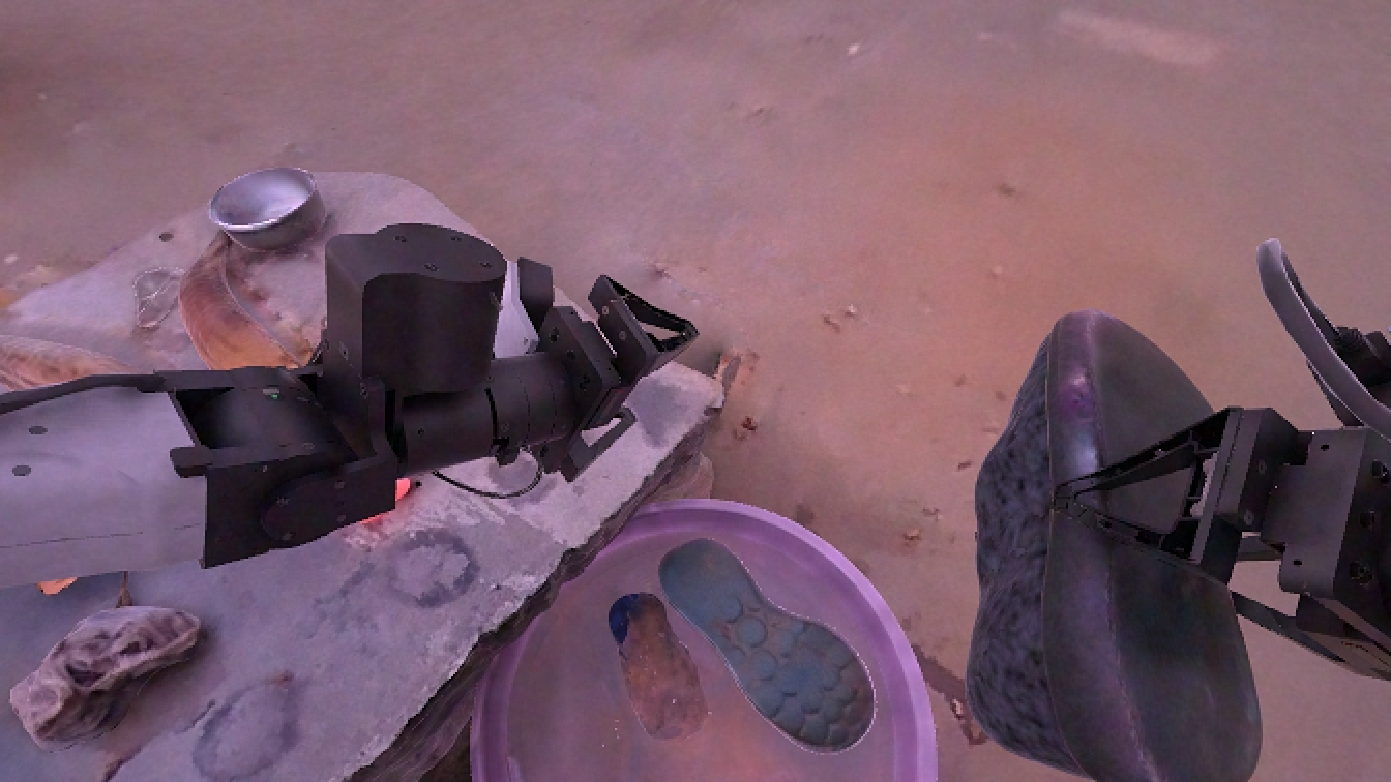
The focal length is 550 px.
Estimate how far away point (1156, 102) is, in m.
1.42
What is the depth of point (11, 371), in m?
0.57
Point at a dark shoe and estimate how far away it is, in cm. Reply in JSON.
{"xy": [1100, 683], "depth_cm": 23.4}
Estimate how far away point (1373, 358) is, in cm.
21.7
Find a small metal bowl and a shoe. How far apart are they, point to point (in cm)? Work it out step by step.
Small metal bowl: at (255, 212), depth ≈ 81.4 cm
Shoe: at (797, 677), depth ≈ 59.2 cm
Offset in the image plane ≈ 95.0 cm
Depth offset = 81.4 - 59.2 = 22.2 cm
Straight-line distance = √(offset in the image plane² + depth offset²) = √(95.0² + 22.2²) = 97.6 cm
